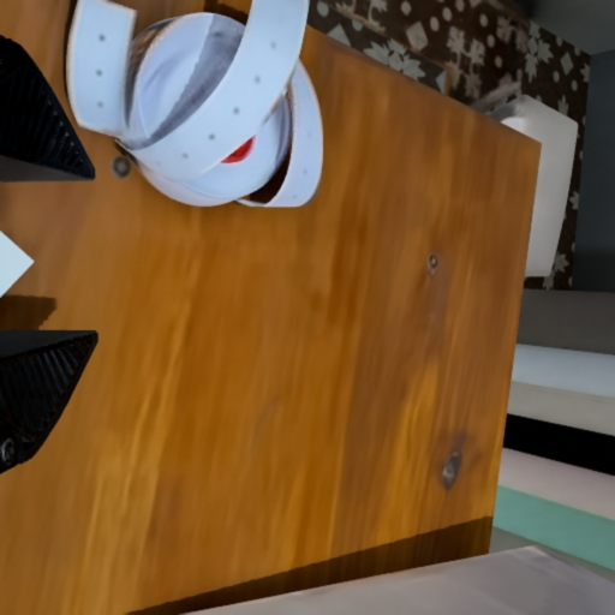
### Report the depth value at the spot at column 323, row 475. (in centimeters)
32.9

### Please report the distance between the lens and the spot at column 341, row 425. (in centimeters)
33.5

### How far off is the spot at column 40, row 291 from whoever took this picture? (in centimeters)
24.1

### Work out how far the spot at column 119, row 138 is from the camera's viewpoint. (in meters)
0.255

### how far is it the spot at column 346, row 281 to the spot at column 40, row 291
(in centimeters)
14.4

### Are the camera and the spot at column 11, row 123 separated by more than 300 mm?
no

